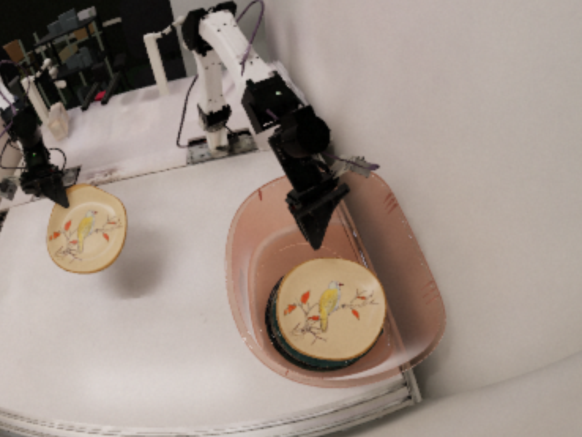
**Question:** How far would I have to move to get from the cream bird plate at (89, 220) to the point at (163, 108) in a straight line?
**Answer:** About 0.681 m

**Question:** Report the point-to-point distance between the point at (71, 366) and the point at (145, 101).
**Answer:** About 1.050 m

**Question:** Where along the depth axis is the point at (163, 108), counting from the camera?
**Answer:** About 1.042 m

